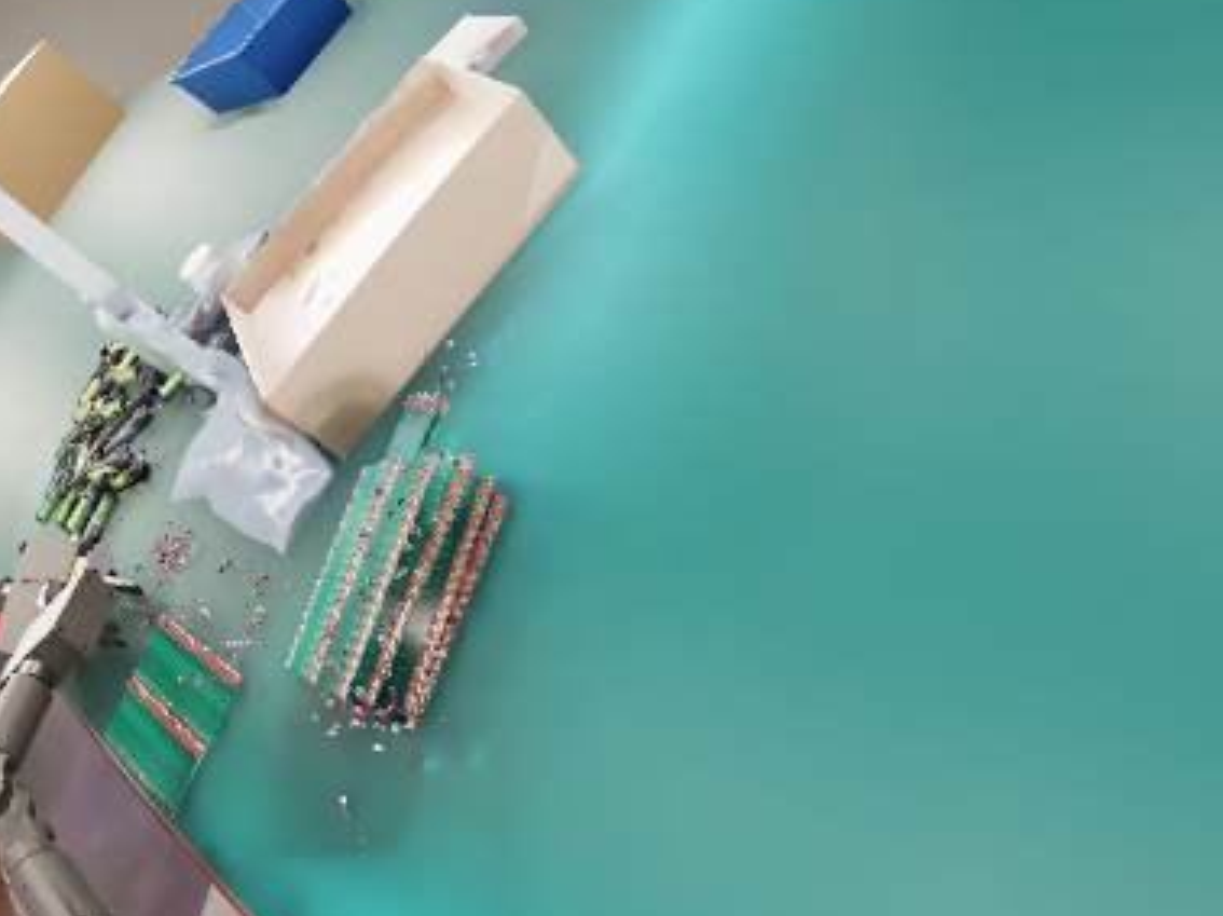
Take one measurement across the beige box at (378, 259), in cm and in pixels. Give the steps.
Actual size ≈ 40.2 cm
Endpoints: (262, 400), (518, 91)
Apparent size = √((518 - 262)² + (400 - 91)²) = 401 px
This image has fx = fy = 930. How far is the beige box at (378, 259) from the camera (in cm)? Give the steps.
Depth = focal length × actual size / apparent size = 930 × 40.2 / 401 = 93.2 cm
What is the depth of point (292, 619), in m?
0.860
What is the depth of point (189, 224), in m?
1.691
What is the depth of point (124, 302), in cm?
106.4
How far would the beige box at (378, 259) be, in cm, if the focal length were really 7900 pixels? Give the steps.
Depth = focal length × actual size / apparent size = 7900 × 40.2 / 401 = 792.0 cm
